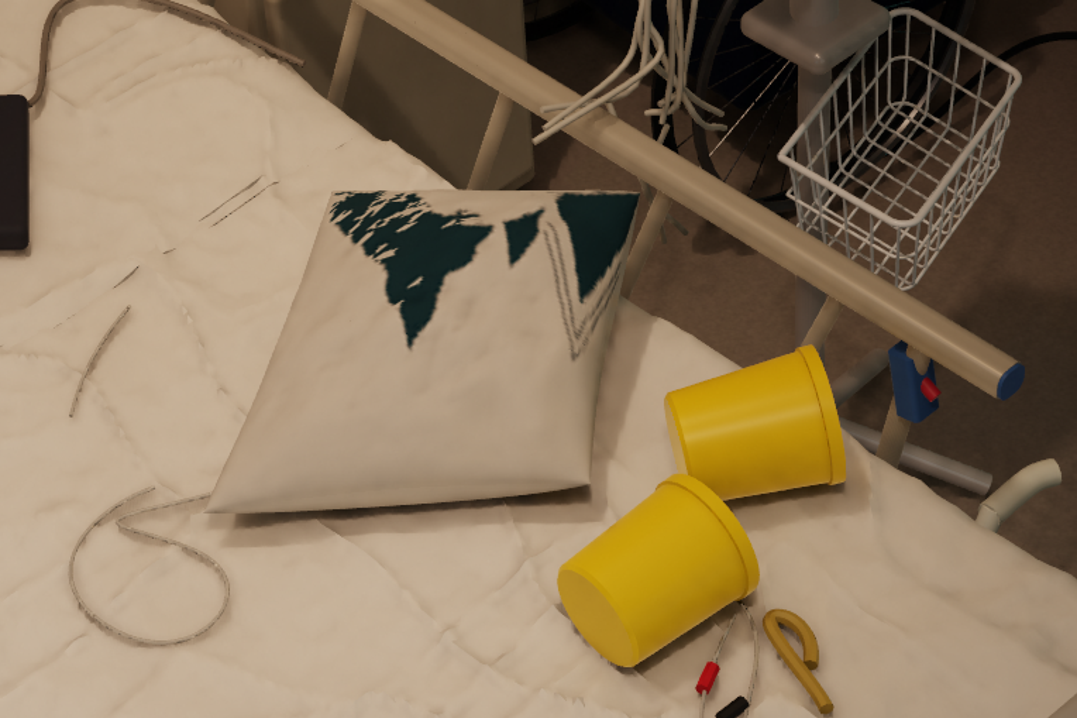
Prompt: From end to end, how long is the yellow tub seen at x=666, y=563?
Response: approximately 0.18 metres

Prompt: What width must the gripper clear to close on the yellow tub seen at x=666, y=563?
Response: approximately 0.11 metres

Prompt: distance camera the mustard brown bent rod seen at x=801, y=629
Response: approximately 2.77 metres

